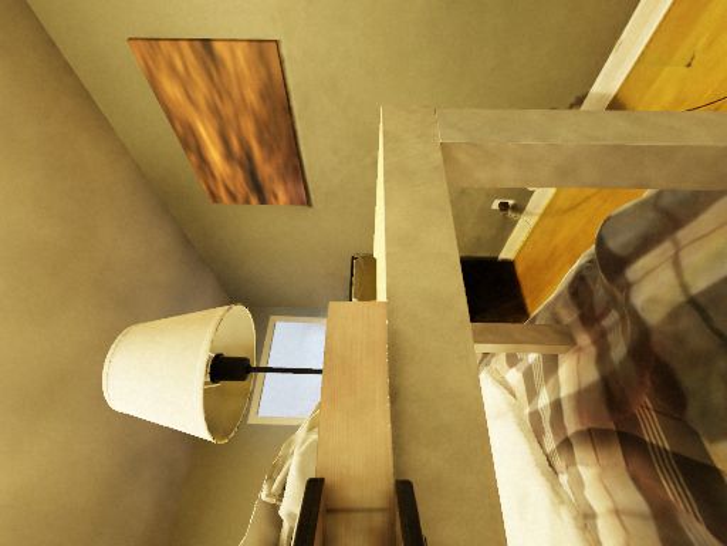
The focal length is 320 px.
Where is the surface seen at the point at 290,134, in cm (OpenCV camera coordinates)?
(-37.5, -71.0, 165.1)

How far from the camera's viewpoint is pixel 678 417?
412mm

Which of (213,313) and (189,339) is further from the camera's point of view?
(213,313)

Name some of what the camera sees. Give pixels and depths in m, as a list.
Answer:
- table lamp (152, 361): 0.476 m

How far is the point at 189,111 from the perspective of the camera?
1567 millimetres

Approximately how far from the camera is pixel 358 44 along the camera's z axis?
133.8 cm

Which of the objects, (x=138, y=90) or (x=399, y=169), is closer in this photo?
(x=399, y=169)

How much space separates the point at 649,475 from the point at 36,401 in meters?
1.98

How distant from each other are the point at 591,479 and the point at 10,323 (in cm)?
188.3

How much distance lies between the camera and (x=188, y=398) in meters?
0.46

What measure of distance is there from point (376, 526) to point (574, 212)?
1.98 meters

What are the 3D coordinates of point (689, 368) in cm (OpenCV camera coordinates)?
(40.0, 11.8, 39.5)

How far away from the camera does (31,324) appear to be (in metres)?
1.30

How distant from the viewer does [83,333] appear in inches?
60.52

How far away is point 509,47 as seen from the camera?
1.33 meters

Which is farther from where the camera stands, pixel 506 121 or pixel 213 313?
pixel 213 313

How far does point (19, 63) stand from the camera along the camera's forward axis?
1.23 meters

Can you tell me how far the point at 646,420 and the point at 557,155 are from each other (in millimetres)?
443
